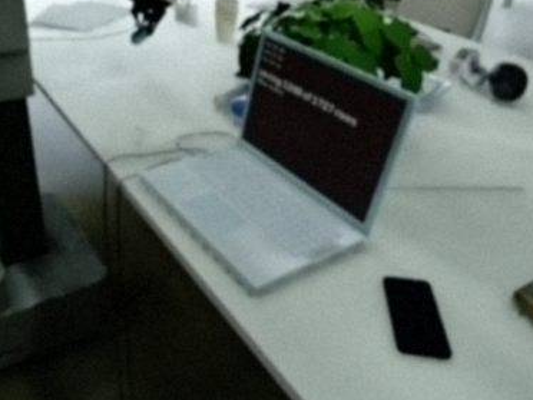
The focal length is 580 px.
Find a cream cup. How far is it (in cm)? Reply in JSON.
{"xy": [224, 33], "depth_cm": 180.1}
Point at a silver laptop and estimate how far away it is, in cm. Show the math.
Pixel: (325, 112)
Endpoints: (213, 254), (367, 74)
Apparent span = √((367 - 213)² + (254 - 74)²) = 237 px
Real span ≈ 38.2 cm
Distance = focal length × real span / apparent span = 580 × 38.2 / 237 = 93.5 cm
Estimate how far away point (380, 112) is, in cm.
91.1
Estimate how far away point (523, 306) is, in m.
0.836
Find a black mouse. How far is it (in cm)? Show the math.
Pixel: (503, 83)
Endpoints: (507, 62), (507, 101)
Apparent span = 101 - 62 = 39 px
Real span ≈ 10.0 cm
Distance = focal length × real span / apparent span = 580 × 10.0 / 39 = 148.7 cm
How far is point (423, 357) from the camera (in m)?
0.774
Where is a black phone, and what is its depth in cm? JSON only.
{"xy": [410, 296], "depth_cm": 86.1}
